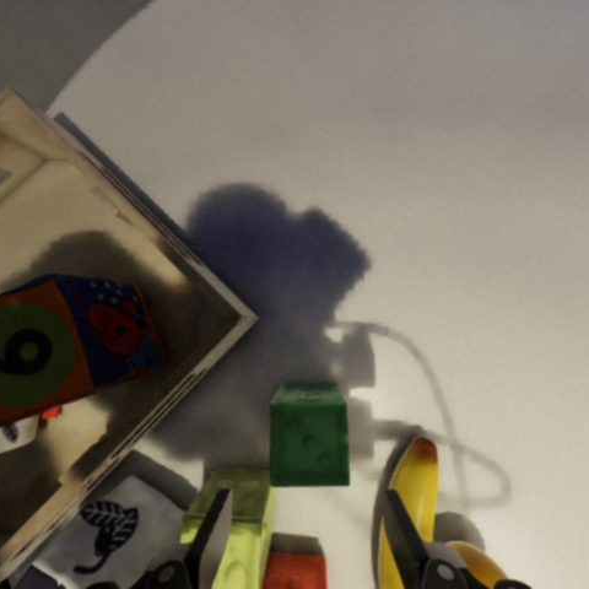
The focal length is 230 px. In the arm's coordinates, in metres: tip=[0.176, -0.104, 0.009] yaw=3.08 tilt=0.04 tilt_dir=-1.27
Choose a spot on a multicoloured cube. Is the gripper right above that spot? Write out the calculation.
Multicoloured cube: at (49, 352)
Spot straight below the gripper: (308, 459)
Offset right in the image ≈ -0.155 m
Offset up in the image ≈ 0.076 m
Image right, in the arm's axes = (cos(yaw), sin(yaw)) = (cos(3.08), sin(3.08)) = (-0.998, 0.062)
Image up, in the arm's axes = (-sin(yaw), cos(yaw)) = (-0.062, -0.998)
Move = offset right · image right + offset up · image up = -0.155 · (-0.998, 0.062) + 0.076 · (-0.062, -0.998) = (0.150, -0.085) m
Goal = tip + move = (0.176, -0.104) + (0.150, -0.085) = (0.326, -0.189) m
Distance to move = √(0.150² + (-0.085)²) = 0.172 m
Lined up (within 0.02 m)? 0.172 ≥ 0.02, so no
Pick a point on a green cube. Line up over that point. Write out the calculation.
Green cube: at (302, 409)
Spot straight below the gripper: (308, 459)
Offset right in the image ≈ -0.004 m
Offset up in the image ≈ 0.033 m
Image right, in the arm's axes = (cos(yaw), sin(yaw)) = (cos(3.08), sin(3.08)) = (-0.998, 0.062)
Image up, in the arm's axes = (-sin(yaw), cos(yaw)) = (-0.062, -0.998)
Move = offset right · image right + offset up · image up = -0.004 · (-0.998, 0.062) + 0.033 · (-0.062, -0.998) = (0.002, -0.033) m
Goal = tip + move = (0.176, -0.104) + (0.002, -0.033) = (0.178, -0.137) m
Distance to move = √(0.002² + (-0.033)²) = 0.033 m
Already lined up (within 0.02 m)? 0.033 ≥ 0.02, so no
